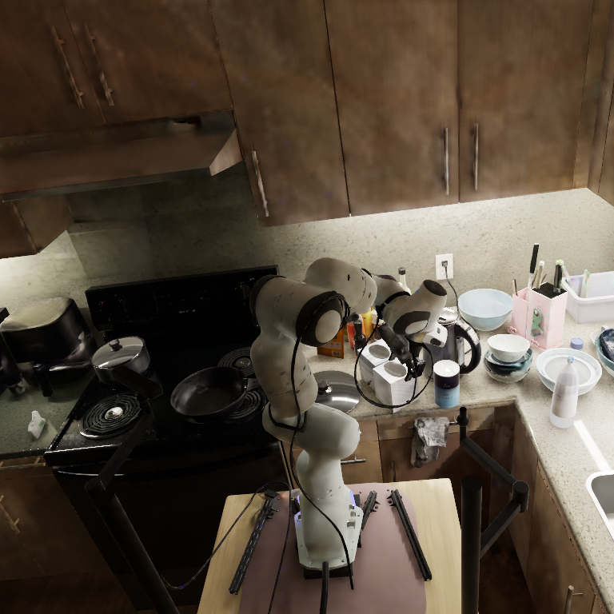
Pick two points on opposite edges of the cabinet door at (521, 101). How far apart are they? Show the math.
Actual size: about 37.4 cm
Edge pixels: (458, 101), (582, 101)
Size in pixels = 582 - 458 = 124 px
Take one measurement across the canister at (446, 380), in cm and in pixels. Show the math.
Actual size: about 15.9 cm
Edge pixels: (446, 359), (446, 407)
Size in pixels = 407 - 359 = 48 px
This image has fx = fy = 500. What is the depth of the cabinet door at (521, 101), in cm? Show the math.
Distance = focal length * actual size / size in pixels = 500 * 37.4 / 124 = 150.8 cm
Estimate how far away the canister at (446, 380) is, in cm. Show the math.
Distance = focal length * actual size / size in pixels = 500 * 15.9 / 48 = 165.6 cm
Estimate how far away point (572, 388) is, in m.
1.47
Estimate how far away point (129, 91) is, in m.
1.44
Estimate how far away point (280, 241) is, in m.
2.02
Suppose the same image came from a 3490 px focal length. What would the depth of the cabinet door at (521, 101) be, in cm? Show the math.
Distance = focal length * actual size / size in pixels = 3490 * 37.4 / 124 = 1052.6 cm
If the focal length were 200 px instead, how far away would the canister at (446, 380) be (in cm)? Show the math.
Distance = focal length * actual size / size in pixels = 200 * 15.9 / 48 = 66.2 cm
